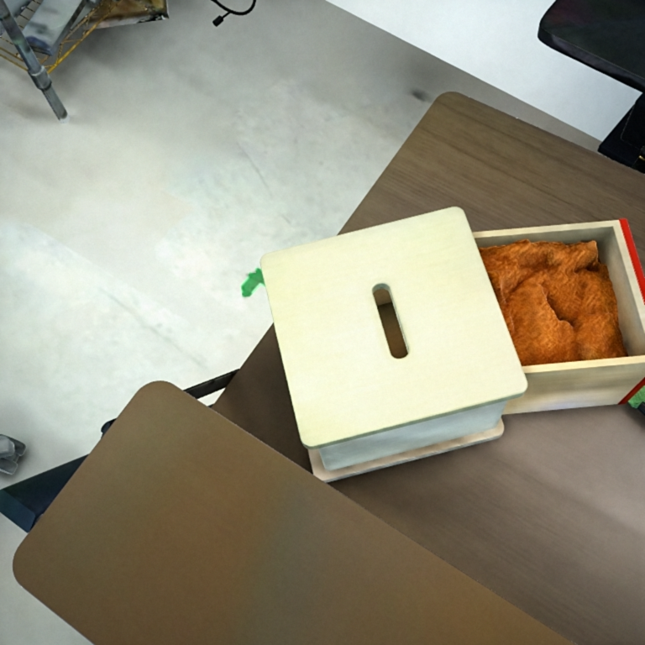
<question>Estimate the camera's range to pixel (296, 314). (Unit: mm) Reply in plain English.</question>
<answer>Estimated at 541 millimetres.</answer>
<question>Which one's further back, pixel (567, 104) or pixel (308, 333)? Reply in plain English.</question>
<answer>Pixel (567, 104) lies farther out.</answer>
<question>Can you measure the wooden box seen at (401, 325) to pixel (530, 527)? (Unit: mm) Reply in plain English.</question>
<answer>Somewhere around 185 millimetres.</answer>
